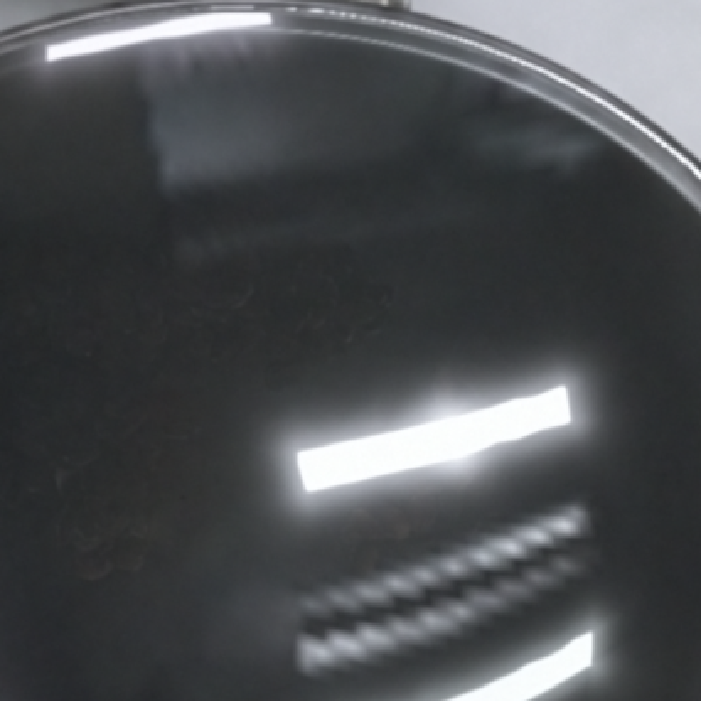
| the glass pot lid at column 462, row 385 observed depth | 112 millimeters |
| pixel column 233, row 4 depth estimate | 107 millimeters |
| camera range to pixel column 85, row 0 | 205 millimeters |
| pixel column 251, row 5 depth (from camera) | 107 millimeters |
| distance the glass pot lid at column 462, row 385 to pixel column 647, row 49 | 169 millimeters |
| 3D distance between pixel column 567, row 34 and pixel column 85, row 0 | 132 millimeters |
| pixel column 567, row 34 distance from viewpoint | 229 millimeters |
| depth of pixel column 647, row 49 | 234 millimeters |
